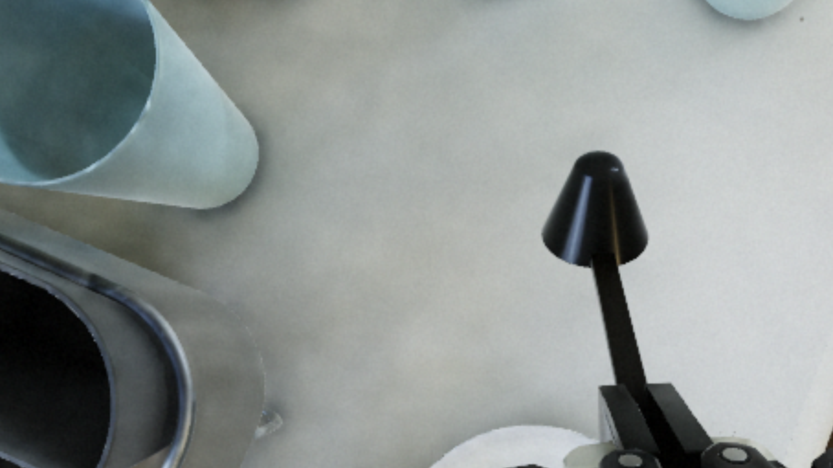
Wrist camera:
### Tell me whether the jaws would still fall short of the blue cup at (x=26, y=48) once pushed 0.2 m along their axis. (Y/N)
N

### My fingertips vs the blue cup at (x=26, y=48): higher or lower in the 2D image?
lower

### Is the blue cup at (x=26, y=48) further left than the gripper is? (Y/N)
Y

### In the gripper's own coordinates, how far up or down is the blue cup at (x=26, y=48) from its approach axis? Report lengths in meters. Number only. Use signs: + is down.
-0.105

